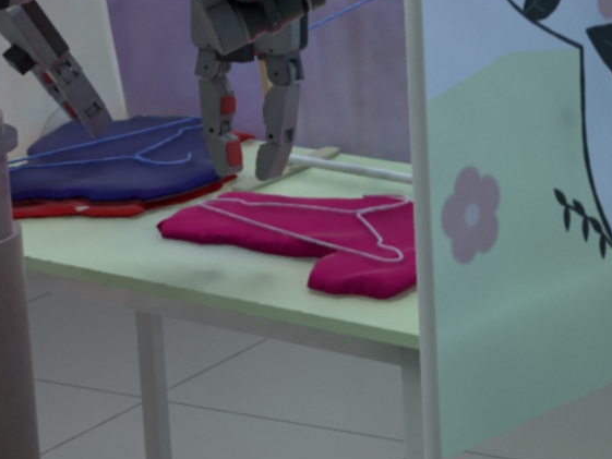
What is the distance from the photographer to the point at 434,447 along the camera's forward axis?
3291mm

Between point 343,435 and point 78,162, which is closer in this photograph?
point 78,162

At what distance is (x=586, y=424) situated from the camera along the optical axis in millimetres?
5173

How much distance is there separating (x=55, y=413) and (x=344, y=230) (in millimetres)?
1825

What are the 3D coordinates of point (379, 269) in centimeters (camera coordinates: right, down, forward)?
(8.7, 4.8, 348.8)

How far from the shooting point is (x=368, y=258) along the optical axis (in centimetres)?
353.2

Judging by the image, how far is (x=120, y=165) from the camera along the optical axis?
4.022m

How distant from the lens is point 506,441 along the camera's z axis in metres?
5.114

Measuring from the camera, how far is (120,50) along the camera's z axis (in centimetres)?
439.1

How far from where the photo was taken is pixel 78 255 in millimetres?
3699

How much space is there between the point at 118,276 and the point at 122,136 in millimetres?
583

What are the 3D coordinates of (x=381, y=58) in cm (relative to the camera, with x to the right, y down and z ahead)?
(10.4, -23.6, 404.1)

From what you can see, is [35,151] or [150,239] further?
[35,151]

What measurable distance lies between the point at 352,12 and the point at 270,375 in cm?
159.0

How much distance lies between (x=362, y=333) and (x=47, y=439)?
6.469 feet

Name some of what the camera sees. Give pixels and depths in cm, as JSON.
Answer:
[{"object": "pink wire hanger", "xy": [381, 208], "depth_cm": 372.7}, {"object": "wooden drying rack", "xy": [324, 154], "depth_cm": 408.8}, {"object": "blue wire hanger", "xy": [140, 158], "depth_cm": 402.5}]

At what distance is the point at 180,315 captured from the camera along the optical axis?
11.828ft

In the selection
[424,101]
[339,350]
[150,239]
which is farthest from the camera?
[150,239]
